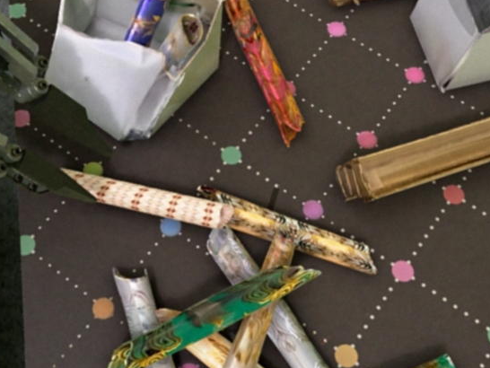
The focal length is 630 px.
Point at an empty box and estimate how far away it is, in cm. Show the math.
Position in the image: (378, 172)
Edge pixels: (444, 132), (457, 171)
Apparent span = sqrt((457 - 444)^2 + (171 - 132)^2) = 41 px
Actual span ≈ 2.6 cm
Distance = focal length * actual span / apparent span = 630 * 2.6 / 41 = 40.0 cm
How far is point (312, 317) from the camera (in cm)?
39.9
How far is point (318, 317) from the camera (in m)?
0.399
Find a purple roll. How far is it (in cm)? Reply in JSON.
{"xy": [143, 33], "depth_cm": 41.6}
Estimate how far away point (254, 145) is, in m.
0.447
